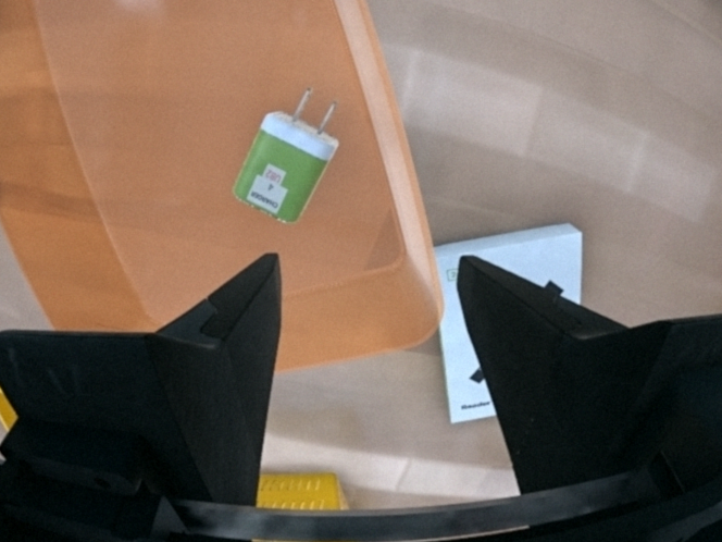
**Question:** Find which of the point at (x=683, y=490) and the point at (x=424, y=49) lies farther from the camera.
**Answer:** It's the point at (x=424, y=49).

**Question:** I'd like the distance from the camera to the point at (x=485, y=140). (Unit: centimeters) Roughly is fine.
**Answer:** I'd estimate 19 centimetres.

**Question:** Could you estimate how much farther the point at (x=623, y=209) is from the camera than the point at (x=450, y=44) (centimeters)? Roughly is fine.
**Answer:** by 3 centimetres

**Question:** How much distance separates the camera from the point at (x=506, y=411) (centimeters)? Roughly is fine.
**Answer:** The depth is 9 centimetres.

